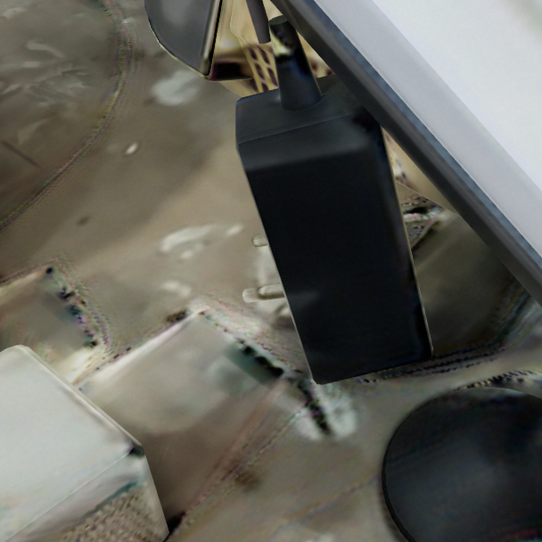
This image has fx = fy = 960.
Question: How far into the scene is the black disc at <534, 502>, counting from the camera?
A. 23.2 cm
B. 79.2 cm
C. 42.9 cm
Answer: A

Question: 66 cm — is the point at <196, 391> closer than that to the camera?
A. Yes
B. No
Answer: A

Question: What distance is there between the point at <338, 242> and the black power adapter at <347, 251> (centimeters)?
Answer: 0.3 cm

Question: farther from camera: the black power adapter at <347, 251> than the point at <193, 167>?
A. Yes
B. No
Answer: B

Question: Give the 3D distance separating the point at <193, 167> and the black disc at <534, 502>.
A. 17.6 cm
B. 10.0 cm
Answer: A

Question: Guess how far the point at <338, 242> is from the lens.
A. 23.2 cm
B. 50.6 cm
Answer: A

Question: How much farther off is the point at <435, 381> than the point at <34, 404>?
A. 2.5 cm
B. 7.8 cm
C. 4.4 cm
D. 13.5 cm
Answer: C

